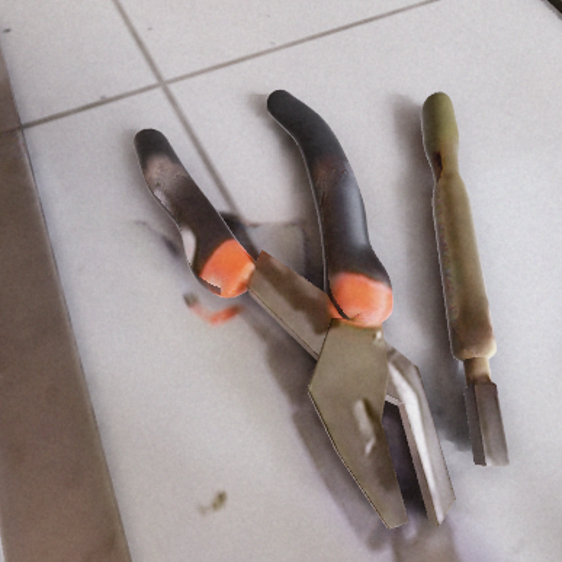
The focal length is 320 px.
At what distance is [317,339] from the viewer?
0.100 metres

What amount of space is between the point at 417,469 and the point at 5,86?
24.1 centimetres

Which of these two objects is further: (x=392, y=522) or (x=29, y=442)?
(x=29, y=442)

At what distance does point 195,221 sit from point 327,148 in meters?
0.058

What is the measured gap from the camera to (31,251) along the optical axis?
0.144 metres

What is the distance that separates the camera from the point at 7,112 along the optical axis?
7.30 inches

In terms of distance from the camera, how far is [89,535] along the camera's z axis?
9.0 centimetres

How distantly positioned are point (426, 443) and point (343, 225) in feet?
0.253

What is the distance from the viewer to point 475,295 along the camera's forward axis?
0.094 meters

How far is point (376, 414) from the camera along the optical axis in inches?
3.31

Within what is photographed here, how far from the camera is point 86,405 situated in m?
0.110

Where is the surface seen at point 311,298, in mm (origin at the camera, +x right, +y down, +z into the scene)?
(13, 7, 107)

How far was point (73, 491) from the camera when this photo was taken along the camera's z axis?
9.7 cm

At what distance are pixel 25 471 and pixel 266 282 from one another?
9.1 cm

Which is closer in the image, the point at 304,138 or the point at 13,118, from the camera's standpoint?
the point at 304,138

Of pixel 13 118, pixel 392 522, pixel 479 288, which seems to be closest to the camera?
pixel 392 522

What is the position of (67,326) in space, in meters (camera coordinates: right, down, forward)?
(-0.069, 0.019, 0.126)
